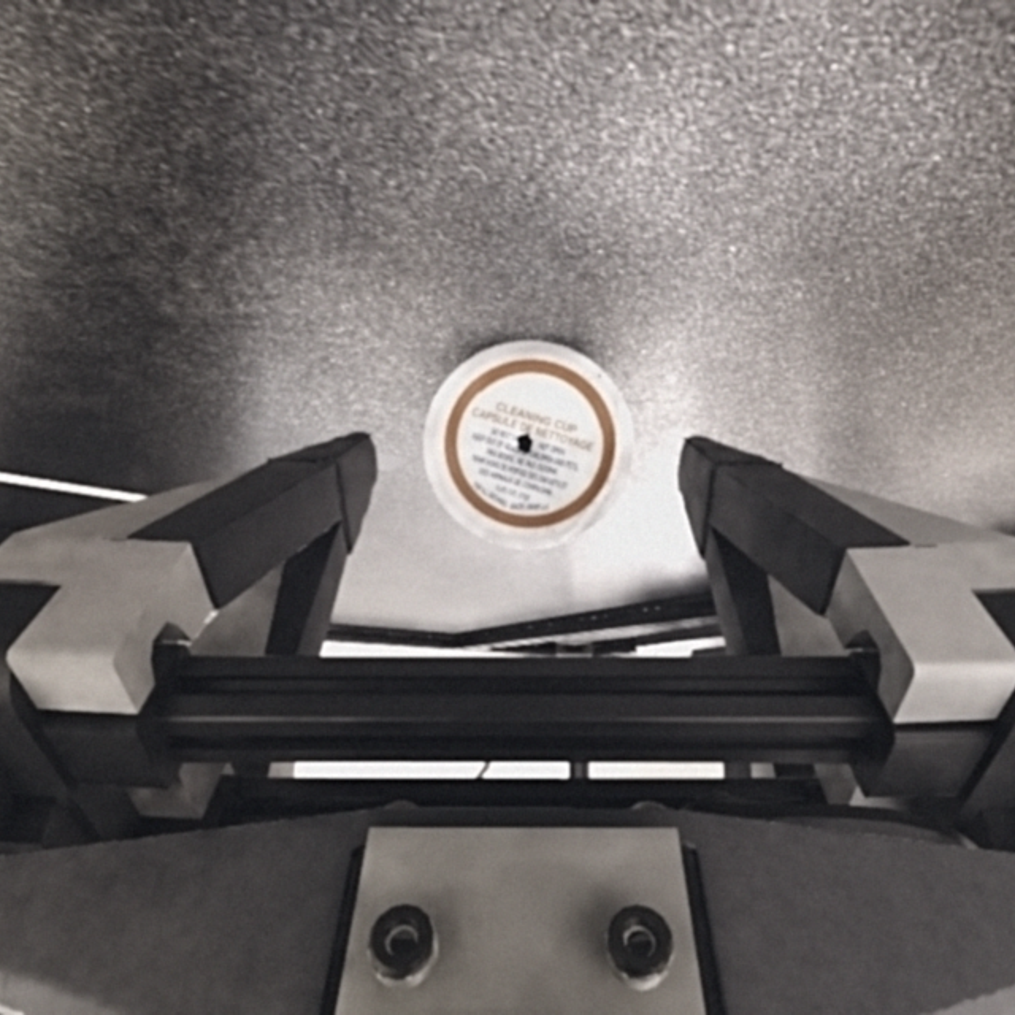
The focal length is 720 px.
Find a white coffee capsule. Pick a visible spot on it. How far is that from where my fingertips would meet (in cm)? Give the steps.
Where the fingertips would meet: pixel (527, 441), depth: about 16.8 cm
White coffee capsule: pixel (538, 465), depth: about 17.3 cm
Ahead = object depth - fingertip depth = 17.3 - 16.8 = 0.5 cm
Right of the fingertips: about 0.3 cm
Down from the fingertips: about 0.5 cm
Distance = sqrt(ahead^2 + right^2 + down^2) = sqrt(0.5^2 + 0.3^2 + 0.5^2) = 0.8 cm
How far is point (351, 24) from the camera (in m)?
0.096
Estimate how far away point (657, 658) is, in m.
0.093
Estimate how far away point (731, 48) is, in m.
0.099
